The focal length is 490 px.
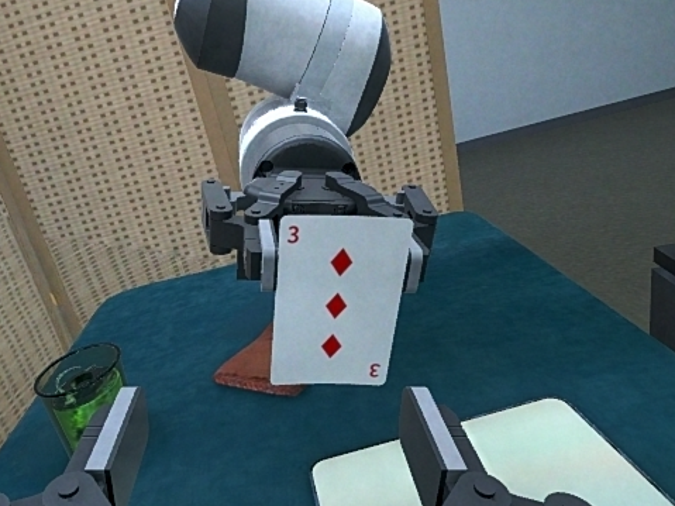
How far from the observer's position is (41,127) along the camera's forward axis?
971 mm

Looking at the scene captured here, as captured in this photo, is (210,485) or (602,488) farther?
(210,485)

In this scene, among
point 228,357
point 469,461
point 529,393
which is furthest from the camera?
point 228,357

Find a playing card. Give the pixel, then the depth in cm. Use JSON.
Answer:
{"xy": [357, 293], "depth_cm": 22.6}

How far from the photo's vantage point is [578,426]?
0.425 m

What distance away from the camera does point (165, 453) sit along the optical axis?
1.564ft

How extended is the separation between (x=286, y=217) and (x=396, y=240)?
0.161 feet

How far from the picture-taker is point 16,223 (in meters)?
1.007

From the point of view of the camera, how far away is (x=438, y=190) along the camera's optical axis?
47.93 inches

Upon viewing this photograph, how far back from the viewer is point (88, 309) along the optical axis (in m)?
1.124

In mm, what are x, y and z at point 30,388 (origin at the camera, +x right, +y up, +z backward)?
(-663, -292, -970)

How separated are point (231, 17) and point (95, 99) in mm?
750

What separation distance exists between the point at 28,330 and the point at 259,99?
0.717 meters

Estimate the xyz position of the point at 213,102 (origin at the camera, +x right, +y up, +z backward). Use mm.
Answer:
(-263, 317, -1004)

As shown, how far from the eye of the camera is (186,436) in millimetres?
495

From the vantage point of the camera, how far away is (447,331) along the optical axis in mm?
587

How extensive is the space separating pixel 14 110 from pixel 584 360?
1.096 metres

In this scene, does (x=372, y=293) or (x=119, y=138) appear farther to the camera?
(x=119, y=138)
